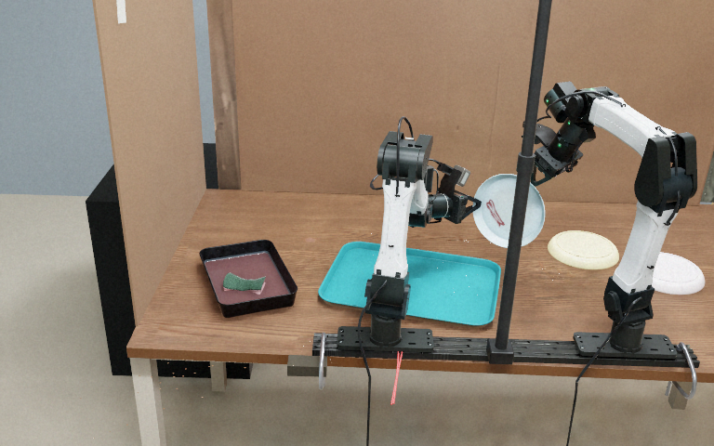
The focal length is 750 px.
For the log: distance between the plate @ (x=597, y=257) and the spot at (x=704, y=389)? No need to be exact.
1.1 m
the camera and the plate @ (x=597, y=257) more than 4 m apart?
no
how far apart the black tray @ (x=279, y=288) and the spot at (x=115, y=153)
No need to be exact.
0.5 m
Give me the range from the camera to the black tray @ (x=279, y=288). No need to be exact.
1.8 m
